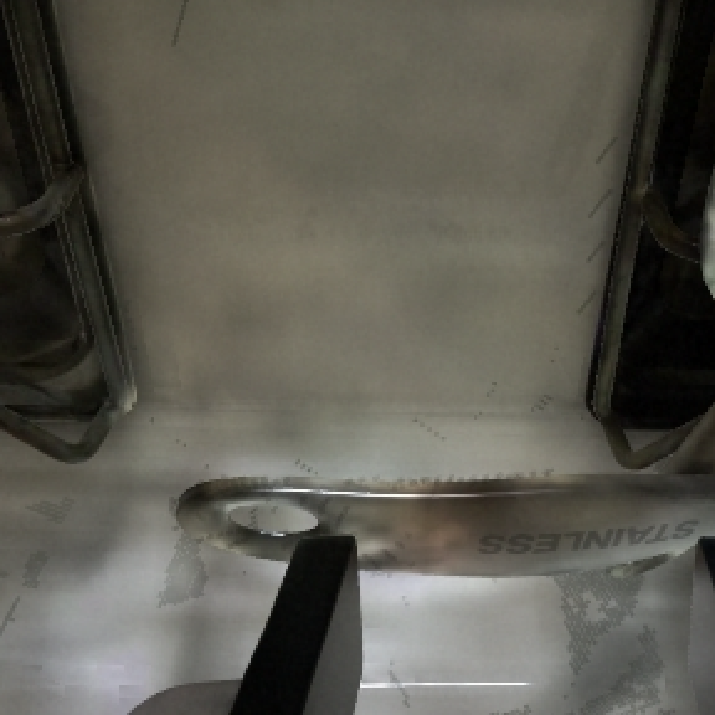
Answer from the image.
Relative to the TCP, is the grate near [11, 418] off to the right?
no
In order to align with pixel [271, 425], should the arm translate left or right?
That's left.
How far is the grate near [11, 418] beyond where the jaws currently end, along the gripper axis? Answer in centimetres.
19.4 cm in the pointing direction.
Please state the horizontal and vertical adjustment that aligns the gripper's axis with pixel [410, 85]. Answer in centimetres.
3.2 cm to the left and 4.5 cm up, then it's aligned.
Forward distance along the tool axis, fingertips to pixel [410, 85]? Answer in centimetres.
Pixel [410, 85] is 19.9 cm ahead.
Along the gripper's pointing direction, how far is the fingertip plane from pixel [50, 487]? Answer in centimetres.
Looks like 24.6 cm.
How far must the arm move sideways so the gripper is aligned with pixel [50, 487]? Answer in centimetres.
About 18.4 cm to the left.
What is the projected distance from the fingertips to pixel [271, 425] along the approach direction? Answer in centimetres.
24.4 cm or so.
